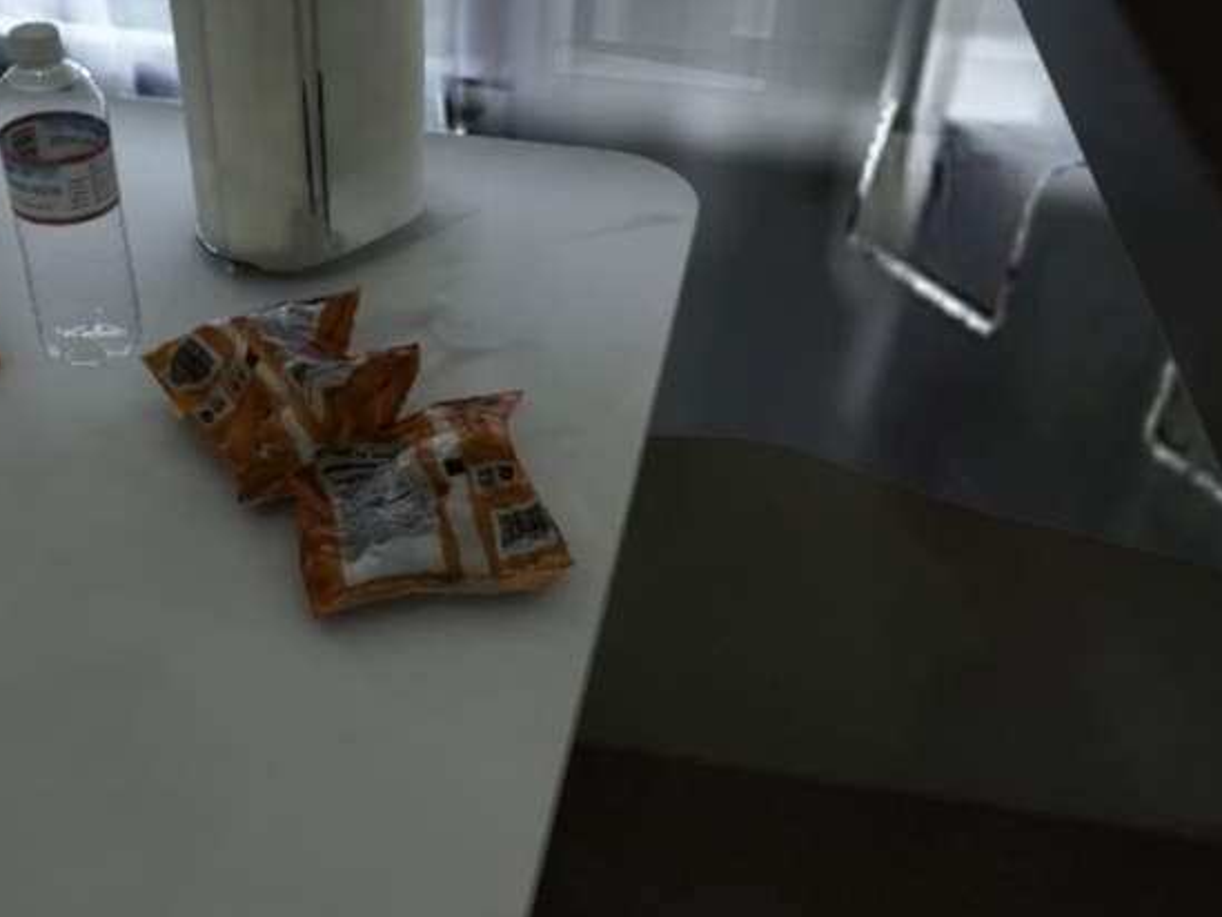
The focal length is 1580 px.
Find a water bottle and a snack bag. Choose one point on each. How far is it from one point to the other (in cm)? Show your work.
Water bottle: at (63, 165), depth: about 86.4 cm
Snack bag: at (421, 490), depth: about 81.4 cm
Offset across the image: about 26.8 cm
Depth offset = 86.4 - 81.4 = 5.0 cm
Total distance = sqrt(offset across the image^2 + depth offset^2) = sqrt(26.8^2 + 5.0^2) = 27.3 cm
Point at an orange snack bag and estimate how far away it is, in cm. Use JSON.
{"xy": [241, 383], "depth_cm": 88.0}
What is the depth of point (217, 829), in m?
0.694
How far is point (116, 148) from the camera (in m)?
1.170
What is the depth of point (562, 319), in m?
0.994
